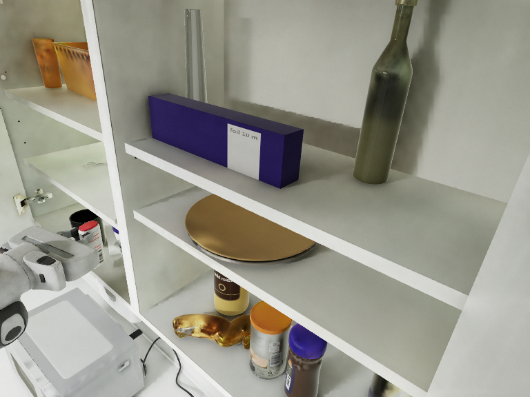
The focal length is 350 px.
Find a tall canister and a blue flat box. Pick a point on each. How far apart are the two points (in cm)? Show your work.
Tall canister: pixel (275, 351), depth ≈ 62.2 cm
Blue flat box: pixel (184, 118), depth ≈ 56.4 cm
Gap in the image plane ≈ 42.8 cm
Depth gap = 62.2 - 56.4 = 5.8 cm
Distance = √(gap in the image plane² + depth gap²) = √(42.8² + 5.8²) = 43.2 cm
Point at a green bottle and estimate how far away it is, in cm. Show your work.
Location: (396, 69)
Edges: (368, 87), (407, 94)
Span in the image = √((407 - 368)² + (94 - 87)²) = 40 px
Actual span ≈ 5.1 cm
Depth = focal length · actual span / span in the image = 350 · 5.1 / 40 = 44.6 cm
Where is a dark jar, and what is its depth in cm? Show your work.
Location: (302, 381)
Edges: (286, 371), (318, 376)
Span in the image = √((318 - 286)² + (376 - 371)²) = 32 px
Actual span ≈ 5.6 cm
Depth = focal length · actual span / span in the image = 350 · 5.6 / 32 = 61.2 cm
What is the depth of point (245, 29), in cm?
66.6
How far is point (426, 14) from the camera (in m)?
0.469
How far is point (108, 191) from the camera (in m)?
0.879
